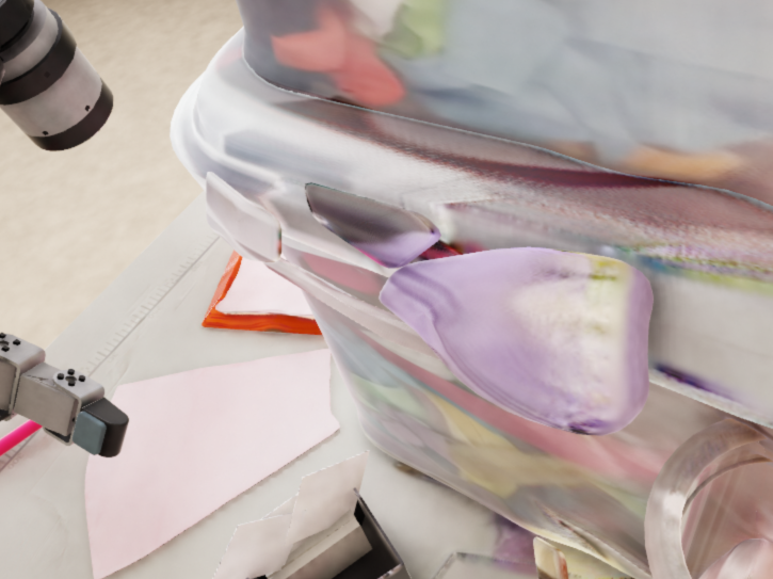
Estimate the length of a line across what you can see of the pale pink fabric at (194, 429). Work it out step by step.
Physical size ≈ 19.0 cm
Endpoints: (85, 501), (318, 349)
Size in pixels = sqrt((318 - 85)^2 + (501 - 349)^2) = 278 px
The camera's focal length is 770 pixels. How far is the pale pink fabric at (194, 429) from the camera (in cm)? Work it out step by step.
Depth = focal length * physical size / size in pixels = 770 * 19.0 / 278 = 52.6 cm
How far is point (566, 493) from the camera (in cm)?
38.8
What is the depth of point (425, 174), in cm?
25.1
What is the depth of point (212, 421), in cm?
55.0
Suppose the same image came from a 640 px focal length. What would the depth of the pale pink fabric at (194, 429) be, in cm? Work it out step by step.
Depth = focal length * physical size / size in pixels = 640 * 19.0 / 278 = 43.7 cm
